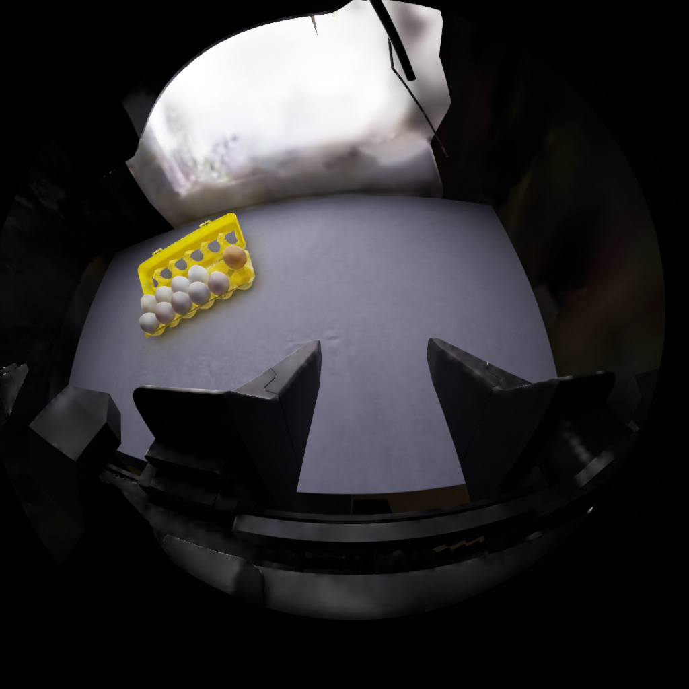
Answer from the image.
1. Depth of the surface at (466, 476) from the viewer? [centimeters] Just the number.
7.3
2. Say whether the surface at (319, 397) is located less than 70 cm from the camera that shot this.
Yes.
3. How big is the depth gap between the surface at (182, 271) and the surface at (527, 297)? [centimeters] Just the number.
6.0
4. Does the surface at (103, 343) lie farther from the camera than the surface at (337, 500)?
No.
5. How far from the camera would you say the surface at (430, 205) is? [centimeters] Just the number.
49.7
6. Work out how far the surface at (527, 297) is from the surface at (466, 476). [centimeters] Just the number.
47.2
